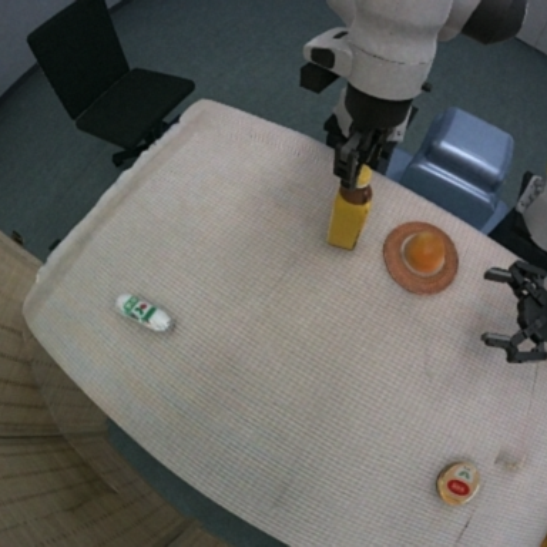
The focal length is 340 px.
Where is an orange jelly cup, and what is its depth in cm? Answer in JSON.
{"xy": [415, 252], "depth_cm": 60.6}
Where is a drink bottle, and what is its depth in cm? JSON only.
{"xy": [344, 237], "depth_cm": 59.8}
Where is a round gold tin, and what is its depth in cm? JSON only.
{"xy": [457, 487], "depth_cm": 46.8}
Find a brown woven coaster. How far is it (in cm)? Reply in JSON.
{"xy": [402, 278], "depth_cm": 62.5}
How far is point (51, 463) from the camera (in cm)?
65.9
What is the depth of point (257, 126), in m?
0.762
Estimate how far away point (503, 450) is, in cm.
51.2
